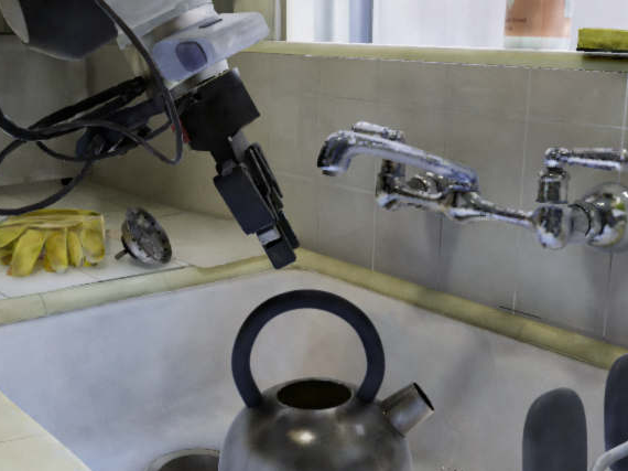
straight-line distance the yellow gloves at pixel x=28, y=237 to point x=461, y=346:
54.4cm
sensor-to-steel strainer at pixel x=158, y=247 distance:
114.0cm
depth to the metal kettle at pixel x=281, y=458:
78.0cm
